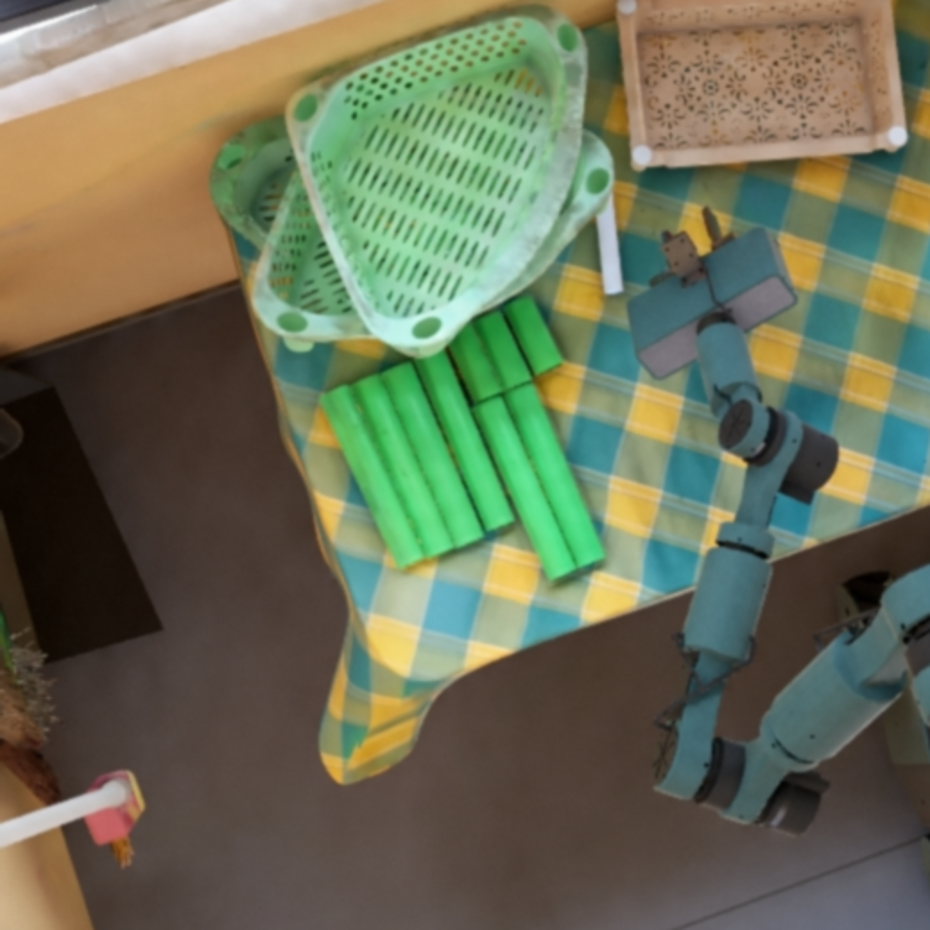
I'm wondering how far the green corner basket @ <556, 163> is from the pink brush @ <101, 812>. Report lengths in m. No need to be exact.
about 0.8 metres
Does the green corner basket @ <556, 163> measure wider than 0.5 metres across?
no
